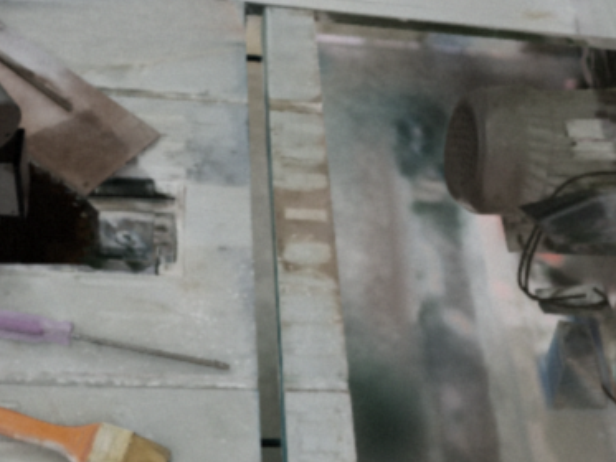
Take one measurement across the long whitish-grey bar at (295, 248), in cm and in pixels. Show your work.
Actual size: about 6.6 cm
Opposite edges: (271, 250), (334, 246)
Size in the image = sqrt((334 - 271)^2 + (250 - 246)^2) = 63 px
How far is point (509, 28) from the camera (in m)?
1.407
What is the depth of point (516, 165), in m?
1.538
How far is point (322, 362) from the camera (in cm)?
105.1
